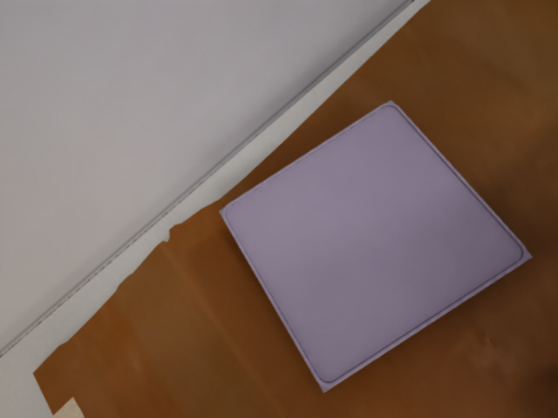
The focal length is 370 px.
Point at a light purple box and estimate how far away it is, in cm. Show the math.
Pixel: (367, 190)
Edges: (270, 302), (462, 177)
Apparent span = √((462 − 270)² + (302 − 177)²) = 229 px
Actual span ≈ 15.3 cm
Depth = focal length × actual span ÷ apparent span = 370 × 15.3 ÷ 229 = 24.7 cm
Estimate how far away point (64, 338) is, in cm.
32.5
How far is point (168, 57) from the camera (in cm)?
22.5
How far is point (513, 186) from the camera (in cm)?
28.9
